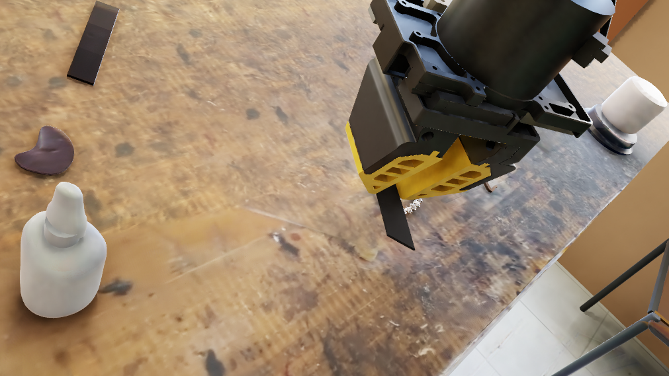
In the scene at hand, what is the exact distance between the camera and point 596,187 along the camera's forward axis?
0.524 meters

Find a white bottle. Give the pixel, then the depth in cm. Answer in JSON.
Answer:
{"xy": [58, 279], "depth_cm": 20.4}

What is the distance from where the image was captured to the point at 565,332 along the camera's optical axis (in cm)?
172.4

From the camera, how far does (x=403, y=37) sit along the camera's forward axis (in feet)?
0.729

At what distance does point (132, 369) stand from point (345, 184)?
0.596 ft

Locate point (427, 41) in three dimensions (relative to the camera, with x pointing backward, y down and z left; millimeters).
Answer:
(-234, -63, -40)

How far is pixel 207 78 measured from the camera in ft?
1.217

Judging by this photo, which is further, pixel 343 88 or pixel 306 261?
pixel 343 88

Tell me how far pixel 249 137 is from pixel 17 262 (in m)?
0.156

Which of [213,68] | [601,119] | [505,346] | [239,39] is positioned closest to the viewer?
[213,68]

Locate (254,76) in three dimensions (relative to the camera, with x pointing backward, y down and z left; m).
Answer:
(-0.395, -0.081, 0.058)

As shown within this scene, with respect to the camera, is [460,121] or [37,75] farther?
[37,75]

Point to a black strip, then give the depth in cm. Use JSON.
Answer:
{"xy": [393, 205], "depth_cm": 30.4}

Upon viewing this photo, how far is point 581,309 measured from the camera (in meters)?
1.824

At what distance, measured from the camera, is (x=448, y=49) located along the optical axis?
23.2 centimetres

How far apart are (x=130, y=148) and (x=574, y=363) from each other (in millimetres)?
1464

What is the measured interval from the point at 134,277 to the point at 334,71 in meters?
0.252

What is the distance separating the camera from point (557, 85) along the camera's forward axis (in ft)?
0.900

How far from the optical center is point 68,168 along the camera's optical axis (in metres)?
0.280
